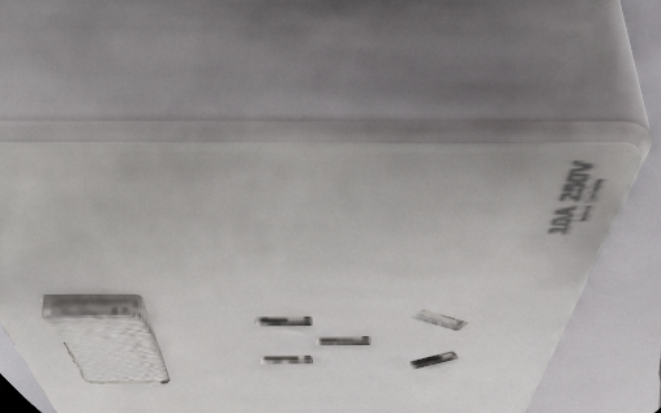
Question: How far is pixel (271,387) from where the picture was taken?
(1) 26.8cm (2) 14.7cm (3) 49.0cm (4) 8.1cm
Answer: 2

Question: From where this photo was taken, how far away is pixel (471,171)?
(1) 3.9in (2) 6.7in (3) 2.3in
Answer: 1

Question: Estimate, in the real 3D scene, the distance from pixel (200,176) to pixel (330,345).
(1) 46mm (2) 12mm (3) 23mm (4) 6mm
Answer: 1

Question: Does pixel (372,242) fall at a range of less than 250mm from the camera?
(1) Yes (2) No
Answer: 1

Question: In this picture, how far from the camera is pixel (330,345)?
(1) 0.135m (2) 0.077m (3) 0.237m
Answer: 1

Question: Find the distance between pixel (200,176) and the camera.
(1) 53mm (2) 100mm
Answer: 2

